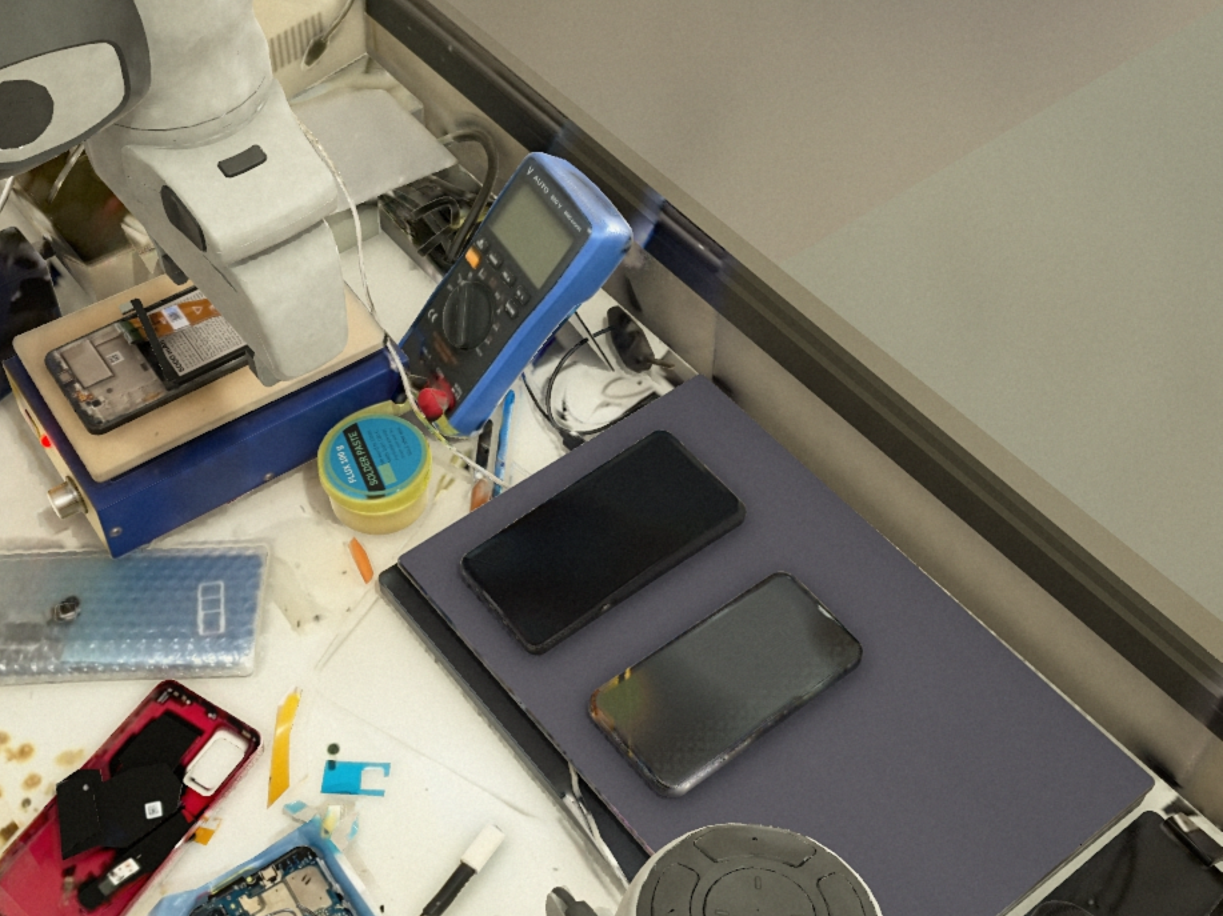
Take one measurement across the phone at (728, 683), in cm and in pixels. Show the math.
Actual size: about 7.4 cm
Endpoints: (688, 628), (765, 735)
Apparent size = sqrt((765 - 688)^2 + (735 - 628)^2) = 132 px
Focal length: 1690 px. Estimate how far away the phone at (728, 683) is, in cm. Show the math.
Depth = focal length * actual size / apparent size = 1690 * 7.4 / 132 = 94.7 cm
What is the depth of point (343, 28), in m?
1.198
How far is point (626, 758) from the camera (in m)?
0.890
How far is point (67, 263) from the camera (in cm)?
114.6
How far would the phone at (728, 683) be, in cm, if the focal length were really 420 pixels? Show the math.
Depth = focal length * actual size / apparent size = 420 * 7.4 / 132 = 23.5 cm
